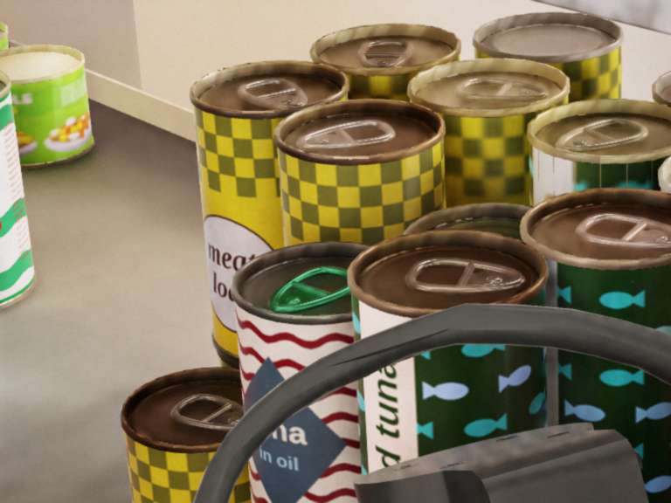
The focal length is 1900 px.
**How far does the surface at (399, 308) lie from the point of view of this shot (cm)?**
49.3 cm

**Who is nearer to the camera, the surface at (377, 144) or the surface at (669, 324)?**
the surface at (669, 324)

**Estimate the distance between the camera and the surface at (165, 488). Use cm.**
63.6 cm

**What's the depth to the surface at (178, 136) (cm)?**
118.7 cm

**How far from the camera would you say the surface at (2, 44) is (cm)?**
121.4 cm

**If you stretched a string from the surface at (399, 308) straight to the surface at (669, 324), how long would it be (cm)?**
8.1 cm

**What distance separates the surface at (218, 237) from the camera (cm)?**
66.2 cm

